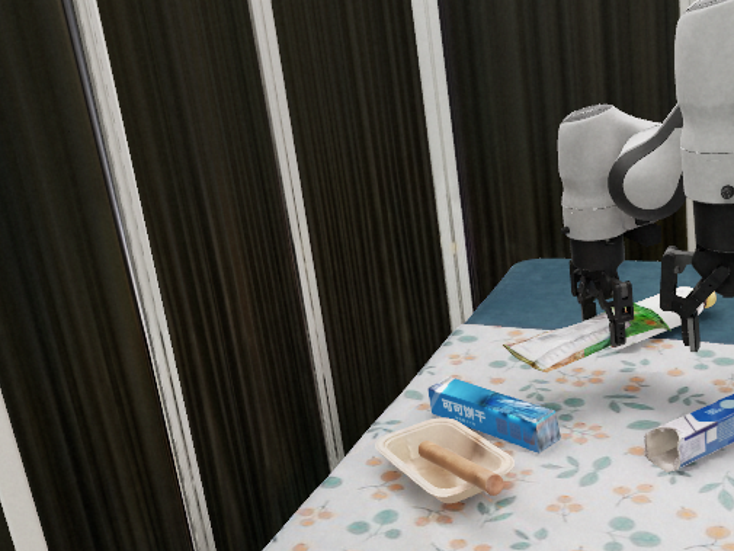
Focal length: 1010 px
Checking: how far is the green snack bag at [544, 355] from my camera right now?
About 1.5 m.
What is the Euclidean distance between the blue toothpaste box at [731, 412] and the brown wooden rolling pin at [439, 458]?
About 0.4 m.
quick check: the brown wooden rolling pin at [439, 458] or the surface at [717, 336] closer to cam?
The brown wooden rolling pin at [439, 458].
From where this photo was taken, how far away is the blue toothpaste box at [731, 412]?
About 1.3 m.
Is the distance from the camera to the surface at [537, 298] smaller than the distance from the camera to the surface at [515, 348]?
No.
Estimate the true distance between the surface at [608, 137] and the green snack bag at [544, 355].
About 0.3 m.
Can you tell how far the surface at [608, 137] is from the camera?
About 1.4 m.
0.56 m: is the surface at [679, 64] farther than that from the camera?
Yes.
